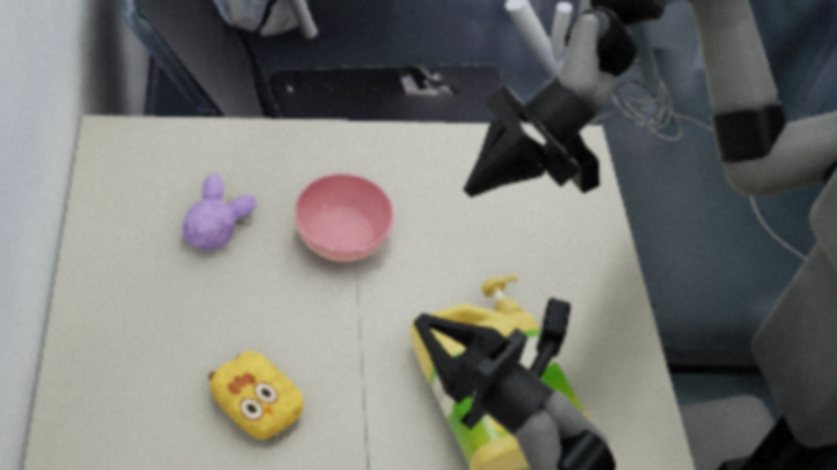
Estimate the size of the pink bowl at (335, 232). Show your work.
Actual size ~ 13.3 cm
Opposite edges: (295, 217), (393, 217)
Apparent size = 393 - 295 = 98 px
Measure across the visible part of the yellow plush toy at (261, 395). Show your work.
Actual size ~ 7.8 cm
Opposite edges: (234, 420), (285, 374)
Apparent size = sqrt((285 - 234)**2 + (420 - 374)**2) = 69 px
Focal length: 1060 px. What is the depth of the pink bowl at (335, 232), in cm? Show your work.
Depth = focal length * actual size / apparent size = 1060 * 13.3 / 98 = 143.9 cm
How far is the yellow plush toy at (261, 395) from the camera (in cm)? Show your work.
Depth = focal length * actual size / apparent size = 1060 * 7.8 / 69 = 119.8 cm
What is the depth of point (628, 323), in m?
1.417
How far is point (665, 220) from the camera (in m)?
2.524
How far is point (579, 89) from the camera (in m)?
1.018
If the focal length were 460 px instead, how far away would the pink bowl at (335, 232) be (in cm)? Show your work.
Depth = focal length * actual size / apparent size = 460 * 13.3 / 98 = 62.4 cm
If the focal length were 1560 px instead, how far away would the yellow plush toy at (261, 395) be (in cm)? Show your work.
Depth = focal length * actual size / apparent size = 1560 * 7.8 / 69 = 176.3 cm
